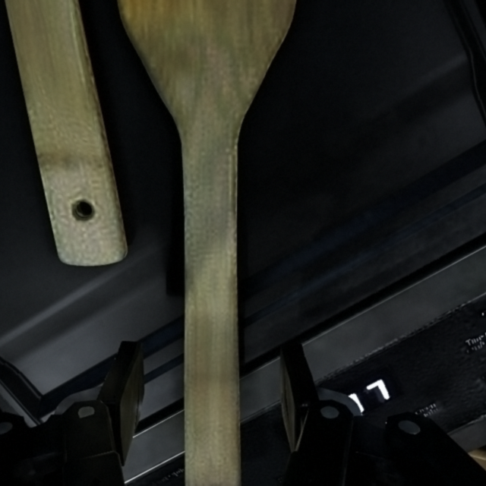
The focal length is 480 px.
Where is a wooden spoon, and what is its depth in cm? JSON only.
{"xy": [62, 54], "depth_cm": 15.7}
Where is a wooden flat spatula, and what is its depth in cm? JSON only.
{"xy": [209, 64], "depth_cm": 15.9}
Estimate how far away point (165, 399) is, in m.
0.202
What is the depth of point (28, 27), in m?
0.155
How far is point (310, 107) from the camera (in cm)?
17.1
